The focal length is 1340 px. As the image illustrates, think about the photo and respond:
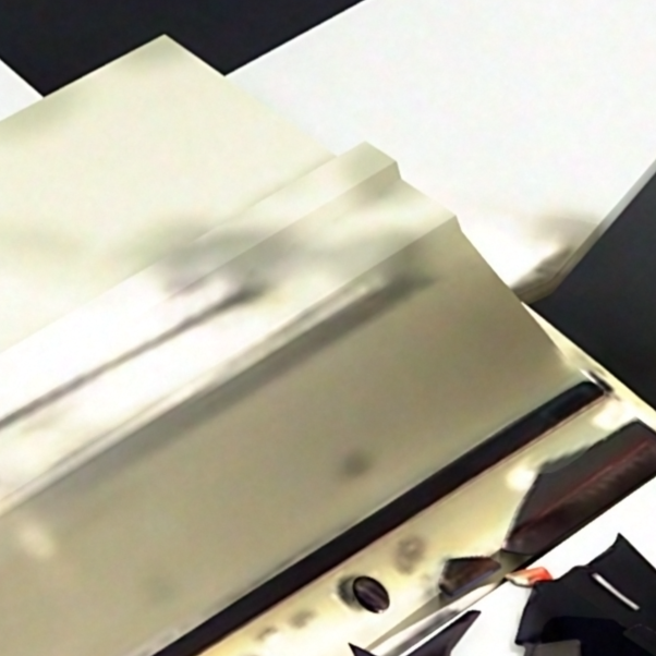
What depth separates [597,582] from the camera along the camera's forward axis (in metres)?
1.517

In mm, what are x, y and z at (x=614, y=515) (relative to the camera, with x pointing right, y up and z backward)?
(330, -217, -1588)

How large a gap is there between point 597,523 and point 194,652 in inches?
19.55

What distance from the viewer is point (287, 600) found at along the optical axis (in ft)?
5.394

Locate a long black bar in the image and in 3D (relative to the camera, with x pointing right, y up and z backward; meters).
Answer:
(269, 596), at (-0.071, -0.326, -1.645)

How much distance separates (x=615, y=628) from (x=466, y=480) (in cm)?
33.0

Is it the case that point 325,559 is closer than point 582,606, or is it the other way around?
point 582,606

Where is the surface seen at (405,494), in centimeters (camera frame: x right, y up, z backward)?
(9.8, -21.1, -172.5)

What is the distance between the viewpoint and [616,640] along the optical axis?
143.6 centimetres

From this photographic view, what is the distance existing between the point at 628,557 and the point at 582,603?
0.300 feet

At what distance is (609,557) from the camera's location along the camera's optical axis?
60.83 inches

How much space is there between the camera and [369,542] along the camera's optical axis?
1.680m

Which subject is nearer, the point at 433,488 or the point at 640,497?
the point at 640,497

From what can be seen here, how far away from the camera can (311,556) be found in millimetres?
1678

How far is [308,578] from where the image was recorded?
1655 millimetres

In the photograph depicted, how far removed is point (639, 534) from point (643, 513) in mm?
30

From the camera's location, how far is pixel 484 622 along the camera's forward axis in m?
1.512
